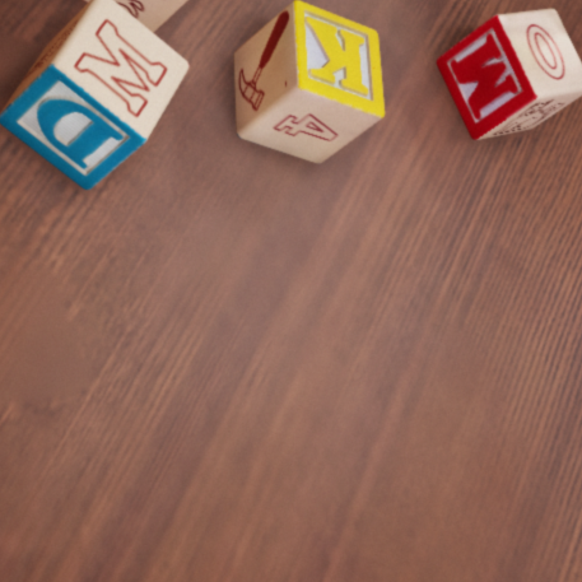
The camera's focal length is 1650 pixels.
Q: How far would I have to move to get from the alphabet block located at x=540, y=66 to the point at x=375, y=581 in a straight line?
A. 173 millimeters
B. 274 millimeters
A: A. 173 millimeters
Q: What's the camera's distance to the alphabet block located at x=540, y=66?
A. 327 millimeters
B. 507 millimeters
A: B. 507 millimeters
Q: Compare the depth of the point at x=506, y=157 and the point at x=325, y=581. Which is farther?
A. the point at x=506, y=157
B. the point at x=325, y=581
A: A. the point at x=506, y=157
